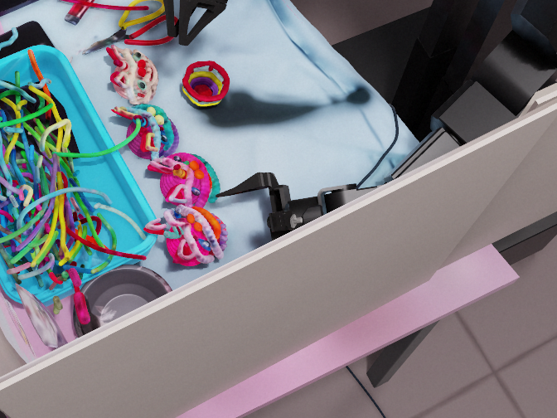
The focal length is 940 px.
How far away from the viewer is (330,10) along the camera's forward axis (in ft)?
8.208

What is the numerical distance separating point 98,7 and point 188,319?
855mm

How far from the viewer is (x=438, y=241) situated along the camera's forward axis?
117.2cm

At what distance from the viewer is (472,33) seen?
5.216ft

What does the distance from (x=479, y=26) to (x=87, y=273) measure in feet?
2.480

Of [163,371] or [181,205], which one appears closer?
[163,371]

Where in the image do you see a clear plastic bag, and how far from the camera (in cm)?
(8, 323), 110.4 cm

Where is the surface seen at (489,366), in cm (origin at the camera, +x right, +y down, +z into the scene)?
(49.1, 36.6, 215.4)

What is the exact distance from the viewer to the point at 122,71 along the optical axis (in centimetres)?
147.3

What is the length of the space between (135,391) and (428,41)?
99.2 centimetres

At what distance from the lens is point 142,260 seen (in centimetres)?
134.6

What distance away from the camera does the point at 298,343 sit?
4.306 feet

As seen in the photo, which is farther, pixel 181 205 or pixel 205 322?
pixel 181 205

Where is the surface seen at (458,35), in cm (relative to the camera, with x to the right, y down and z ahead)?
(33.4, -32.1, 173.8)

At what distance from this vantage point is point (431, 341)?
7.108 ft

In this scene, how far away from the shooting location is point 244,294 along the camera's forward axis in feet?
2.876

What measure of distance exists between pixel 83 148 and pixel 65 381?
704mm
